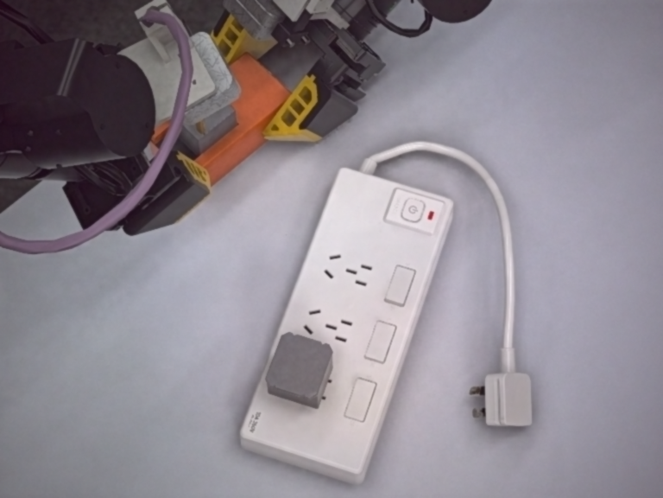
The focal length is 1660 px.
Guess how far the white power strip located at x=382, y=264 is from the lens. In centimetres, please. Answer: 115.7 cm.
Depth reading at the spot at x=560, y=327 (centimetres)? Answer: 116.3 cm.
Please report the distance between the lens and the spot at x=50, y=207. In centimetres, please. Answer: 120.7 cm.
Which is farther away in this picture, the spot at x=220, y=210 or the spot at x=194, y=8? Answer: The spot at x=194, y=8.
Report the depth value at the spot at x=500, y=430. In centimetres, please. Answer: 113.2 cm.
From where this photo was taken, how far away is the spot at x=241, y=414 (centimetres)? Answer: 113.9 cm.
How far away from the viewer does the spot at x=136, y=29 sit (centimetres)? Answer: 199.8 cm.
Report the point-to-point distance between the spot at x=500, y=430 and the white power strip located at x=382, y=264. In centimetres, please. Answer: 14.1 cm.
